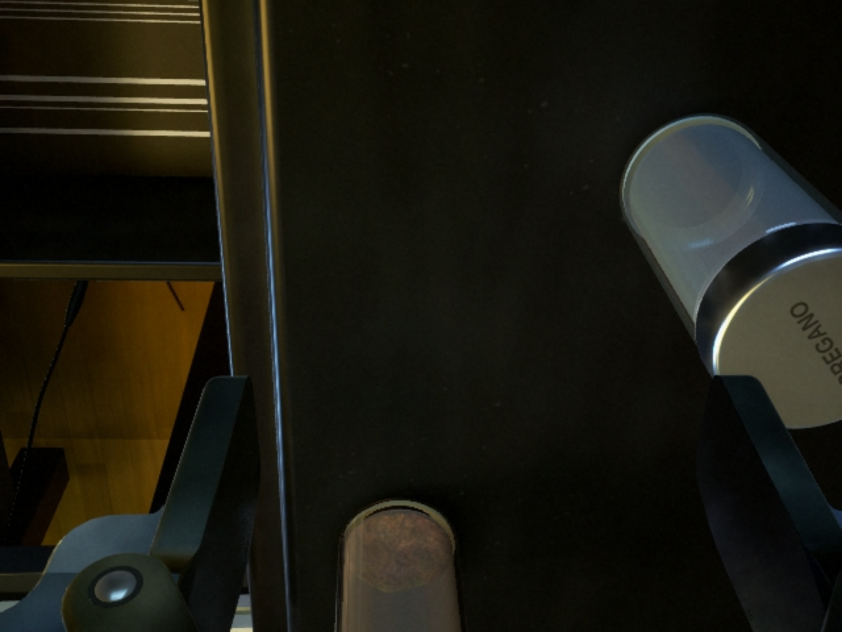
The glass shaker located at (675, 219) sits 94 millimetres from the gripper's fingertips.
Compared with the jaws, point (315, 55) is off to the left.
Measured at the fingertips, my distance to point (451, 520) is 193 millimetres.
The forward offset of point (315, 55) from the gripper's fingertips along the gripper's pointing direction is 124 millimetres.
Point (526, 500) sits 190 millimetres from the gripper's fingertips.
